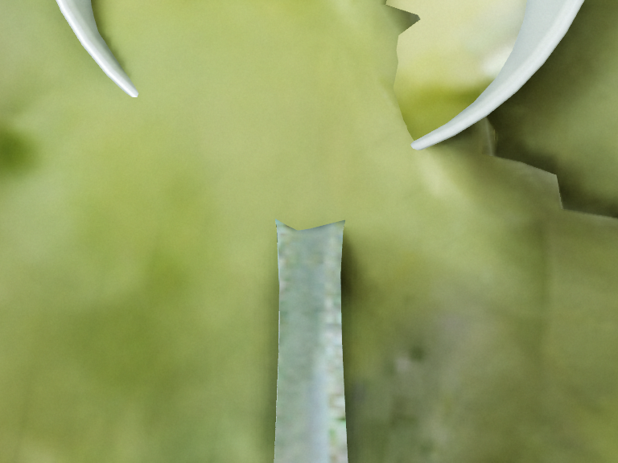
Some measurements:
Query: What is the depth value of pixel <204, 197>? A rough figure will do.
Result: 5 inches
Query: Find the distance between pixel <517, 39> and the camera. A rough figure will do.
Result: 5 inches
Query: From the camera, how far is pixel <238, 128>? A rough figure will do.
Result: 5 inches
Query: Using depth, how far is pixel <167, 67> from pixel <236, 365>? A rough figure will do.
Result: 2 inches
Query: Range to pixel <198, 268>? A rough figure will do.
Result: 5 inches
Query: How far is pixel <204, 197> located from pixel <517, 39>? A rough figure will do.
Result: 2 inches
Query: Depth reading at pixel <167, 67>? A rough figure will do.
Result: 5 inches
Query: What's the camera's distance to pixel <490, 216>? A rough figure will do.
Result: 5 inches
